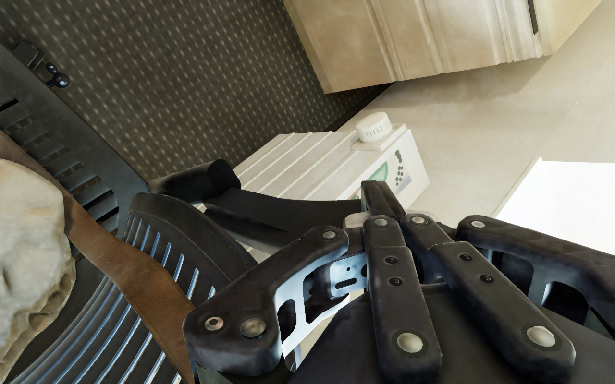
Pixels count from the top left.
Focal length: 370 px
* **the spot at pixel (19, 231) z distance from camera:** 40.6 centimetres
* **the spot at pixel (550, 141) range from camera:** 65.6 centimetres
* **which farther the spot at pixel (260, 190) vs the spot at pixel (266, 160):** the spot at pixel (266, 160)
* **the spot at pixel (266, 160) → the spot at pixel (105, 1) length:** 50.7 centimetres
* **the spot at pixel (105, 1) observed depth:** 84.2 centimetres
* **further back: the spot at pixel (280, 116) or the spot at pixel (375, 245):** the spot at pixel (280, 116)
